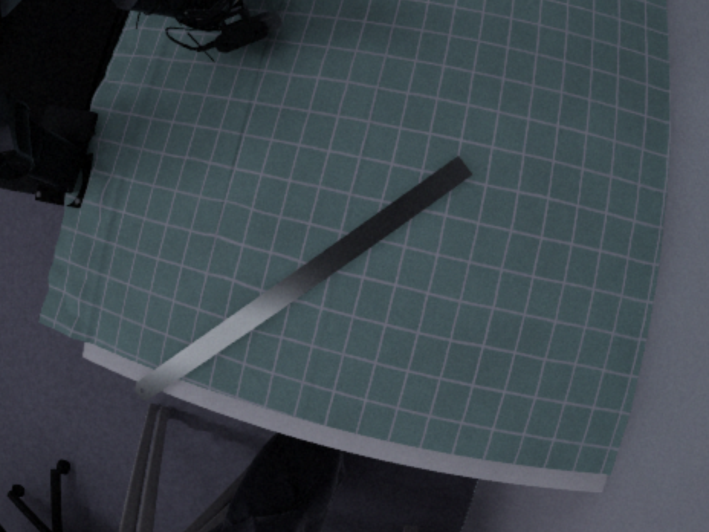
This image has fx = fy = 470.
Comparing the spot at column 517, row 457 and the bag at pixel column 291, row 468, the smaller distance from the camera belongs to the spot at column 517, row 457.
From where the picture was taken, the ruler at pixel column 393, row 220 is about 21.8 in away.
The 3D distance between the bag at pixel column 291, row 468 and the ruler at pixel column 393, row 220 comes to 25.8 in.
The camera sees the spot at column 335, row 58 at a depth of 22.6 in.
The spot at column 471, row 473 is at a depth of 21.0 in.
